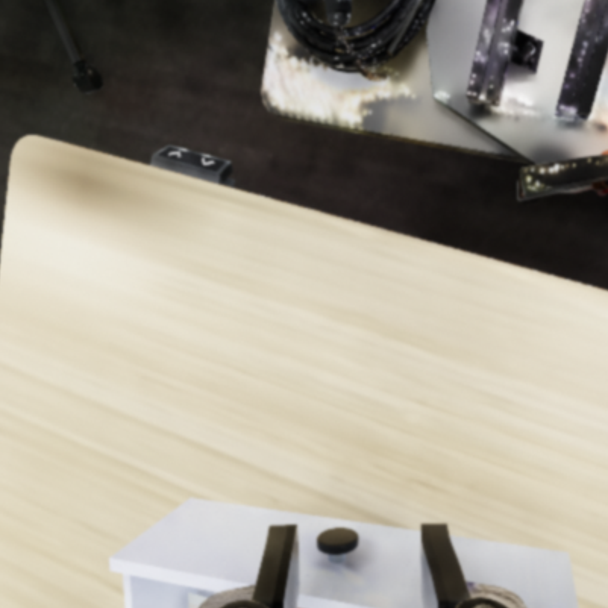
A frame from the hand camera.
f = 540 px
- How much further away from here is point (232, 52) than point (231, 393), in millimetres? Tell me briefly.
- Point (232, 52) is farther from the camera than point (231, 393) by 1007 millimeters.
- How much further away from here is point (102, 438) than point (405, 472), in millimetres? Tell me briefly.
- Point (102, 438) is farther from the camera than point (405, 472) by 80 millimeters.
- How much further away from here is point (302, 28) than point (194, 319), in millimetres? Tell me briefly.
- Point (302, 28) is farther from the camera than point (194, 319) by 61 millimeters.
